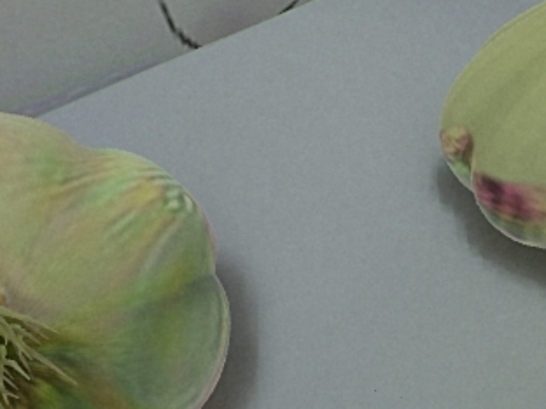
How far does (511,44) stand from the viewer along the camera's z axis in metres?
0.053

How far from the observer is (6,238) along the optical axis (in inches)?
1.76

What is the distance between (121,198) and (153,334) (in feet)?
0.055

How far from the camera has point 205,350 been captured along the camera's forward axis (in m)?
0.054

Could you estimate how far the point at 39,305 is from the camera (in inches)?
1.75

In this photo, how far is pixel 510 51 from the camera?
0.172 ft

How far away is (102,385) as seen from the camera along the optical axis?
46 mm

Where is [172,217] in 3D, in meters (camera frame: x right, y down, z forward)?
(-0.012, 0.001, 0.054)

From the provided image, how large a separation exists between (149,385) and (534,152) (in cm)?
6.1

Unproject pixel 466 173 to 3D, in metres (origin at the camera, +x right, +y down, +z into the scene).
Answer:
(0.044, -0.007, 0.069)

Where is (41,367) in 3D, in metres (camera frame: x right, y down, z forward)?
(-0.020, 0.014, 0.043)

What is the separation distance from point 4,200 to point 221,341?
3.2cm

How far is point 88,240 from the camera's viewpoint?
0.156 ft

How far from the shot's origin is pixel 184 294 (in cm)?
5.3

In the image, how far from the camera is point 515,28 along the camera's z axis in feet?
0.178

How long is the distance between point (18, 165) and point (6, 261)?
1.0 centimetres

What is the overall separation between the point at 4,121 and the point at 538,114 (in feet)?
0.243
